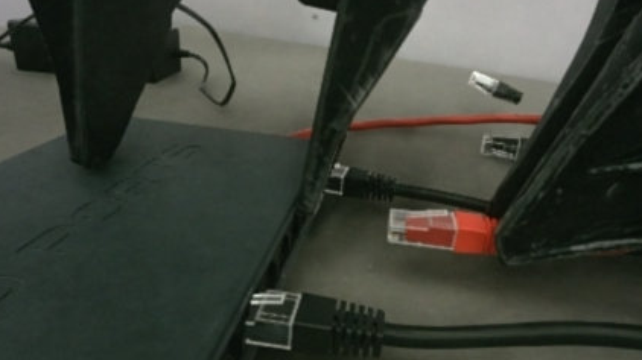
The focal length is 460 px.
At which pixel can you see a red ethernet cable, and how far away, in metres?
(420,120), 0.310 metres

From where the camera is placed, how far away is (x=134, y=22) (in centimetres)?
16.6

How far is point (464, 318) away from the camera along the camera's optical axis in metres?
0.138

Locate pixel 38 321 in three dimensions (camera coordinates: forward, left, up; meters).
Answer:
(0.095, 0.054, -0.028)

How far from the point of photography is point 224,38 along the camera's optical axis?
2.113 feet

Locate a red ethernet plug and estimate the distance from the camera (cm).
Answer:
(478,231), 13.9 cm

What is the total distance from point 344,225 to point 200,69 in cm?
31.4

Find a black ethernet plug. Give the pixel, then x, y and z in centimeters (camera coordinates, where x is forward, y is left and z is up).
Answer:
[495, 91], at (34.8, -13.9, 6.9)

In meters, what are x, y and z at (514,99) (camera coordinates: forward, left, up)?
(0.346, -0.155, 0.063)

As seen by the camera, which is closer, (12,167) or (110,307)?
(110,307)

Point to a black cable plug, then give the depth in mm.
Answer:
(353, 180), 187 mm

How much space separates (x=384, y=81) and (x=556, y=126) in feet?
1.132

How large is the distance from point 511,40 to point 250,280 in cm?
54.5

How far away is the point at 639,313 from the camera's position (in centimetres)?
14.3

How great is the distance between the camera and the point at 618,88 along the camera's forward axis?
0.334 feet

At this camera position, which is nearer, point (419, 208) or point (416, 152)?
point (419, 208)

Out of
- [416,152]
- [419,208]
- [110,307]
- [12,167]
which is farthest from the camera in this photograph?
[416,152]

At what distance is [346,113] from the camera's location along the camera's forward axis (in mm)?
135

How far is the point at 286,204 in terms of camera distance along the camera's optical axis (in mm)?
146

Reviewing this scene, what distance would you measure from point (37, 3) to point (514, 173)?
0.494ft

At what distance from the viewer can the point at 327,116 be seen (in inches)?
5.36
